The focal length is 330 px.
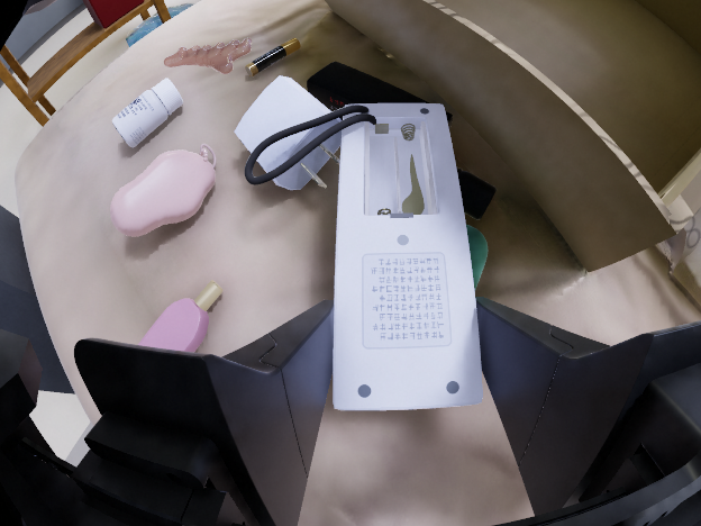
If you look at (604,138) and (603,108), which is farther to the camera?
(603,108)

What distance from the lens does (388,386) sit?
0.09 m

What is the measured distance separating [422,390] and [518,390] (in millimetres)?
29

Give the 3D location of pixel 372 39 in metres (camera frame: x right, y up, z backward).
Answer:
(0.013, 0.167, -0.207)

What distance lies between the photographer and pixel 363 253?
107 mm

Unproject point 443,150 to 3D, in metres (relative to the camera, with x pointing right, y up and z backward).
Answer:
(0.036, 0.044, -0.120)

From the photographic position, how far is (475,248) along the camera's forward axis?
0.12 meters

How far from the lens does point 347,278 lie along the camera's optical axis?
104mm

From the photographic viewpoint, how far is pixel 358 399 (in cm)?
9.0

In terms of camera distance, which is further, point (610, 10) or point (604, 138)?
point (610, 10)

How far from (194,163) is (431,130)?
0.12 metres

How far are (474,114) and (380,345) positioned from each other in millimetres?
122

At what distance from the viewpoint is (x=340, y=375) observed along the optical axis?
3.67 inches

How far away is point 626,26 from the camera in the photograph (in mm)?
119

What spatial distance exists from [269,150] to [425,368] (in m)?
0.11

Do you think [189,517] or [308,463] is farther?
[308,463]

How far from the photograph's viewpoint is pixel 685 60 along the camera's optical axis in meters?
0.10
